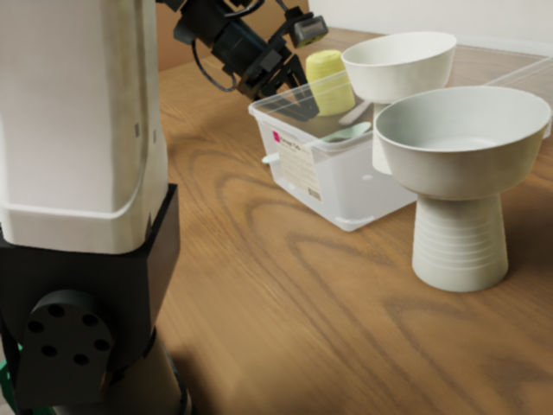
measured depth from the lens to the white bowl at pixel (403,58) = 593 mm
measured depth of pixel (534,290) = 388 mm
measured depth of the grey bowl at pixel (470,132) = 419 mm
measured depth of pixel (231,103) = 940 mm
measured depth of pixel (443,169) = 332 mm
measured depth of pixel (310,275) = 457 mm
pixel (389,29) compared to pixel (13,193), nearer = Pixel (13,193)
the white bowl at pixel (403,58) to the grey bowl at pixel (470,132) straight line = 207 mm
